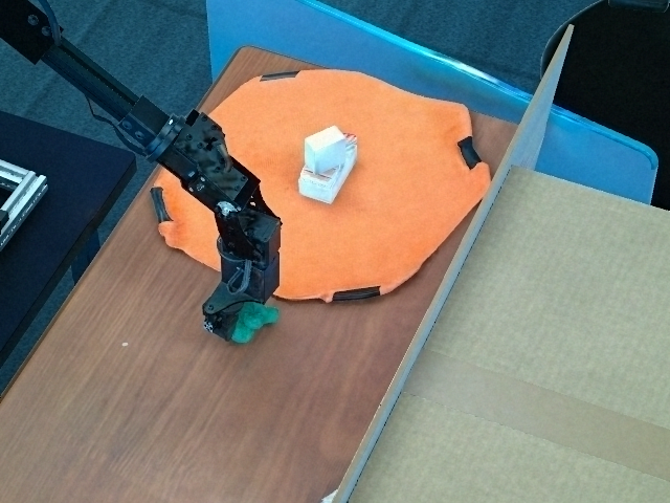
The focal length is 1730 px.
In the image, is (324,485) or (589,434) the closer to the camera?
(589,434)

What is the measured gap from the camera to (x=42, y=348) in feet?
5.27

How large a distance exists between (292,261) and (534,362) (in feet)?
1.08

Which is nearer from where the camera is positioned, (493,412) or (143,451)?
(493,412)

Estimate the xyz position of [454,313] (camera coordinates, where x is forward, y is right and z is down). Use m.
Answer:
(1.458, 0.101, 0.052)

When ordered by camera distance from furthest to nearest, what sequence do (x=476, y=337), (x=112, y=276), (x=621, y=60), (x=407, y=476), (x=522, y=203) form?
(x=621, y=60) → (x=112, y=276) → (x=522, y=203) → (x=476, y=337) → (x=407, y=476)

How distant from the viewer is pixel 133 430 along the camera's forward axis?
1.55 m

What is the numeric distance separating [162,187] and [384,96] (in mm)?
258

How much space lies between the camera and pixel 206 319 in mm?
1544

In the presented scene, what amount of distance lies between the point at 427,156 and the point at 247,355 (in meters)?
0.30

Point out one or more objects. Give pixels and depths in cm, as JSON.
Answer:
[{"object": "thin flat panel", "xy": [519, 153], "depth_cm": 160.6}]

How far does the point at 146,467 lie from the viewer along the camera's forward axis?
152.1 cm

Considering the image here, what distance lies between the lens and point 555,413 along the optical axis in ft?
4.56

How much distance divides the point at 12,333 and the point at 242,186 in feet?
1.14

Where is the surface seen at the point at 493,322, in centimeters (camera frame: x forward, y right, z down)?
(145.2, 13.3, 5.9)

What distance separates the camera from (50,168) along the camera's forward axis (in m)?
1.82

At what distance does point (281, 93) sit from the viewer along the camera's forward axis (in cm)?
181.7

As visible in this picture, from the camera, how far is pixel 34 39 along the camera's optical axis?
1411 mm
